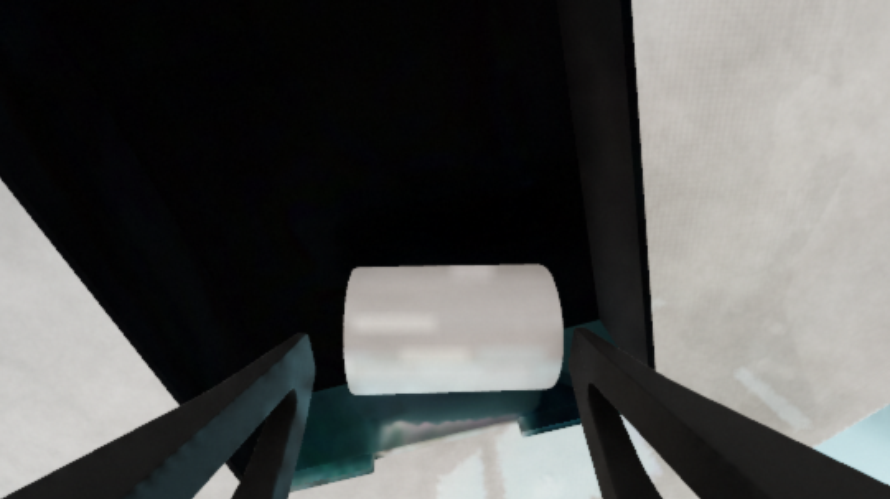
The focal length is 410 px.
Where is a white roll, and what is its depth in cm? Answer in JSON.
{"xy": [442, 331], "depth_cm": 11.0}
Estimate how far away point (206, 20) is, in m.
0.105
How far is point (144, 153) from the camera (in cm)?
11.9
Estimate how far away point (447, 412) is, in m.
0.135
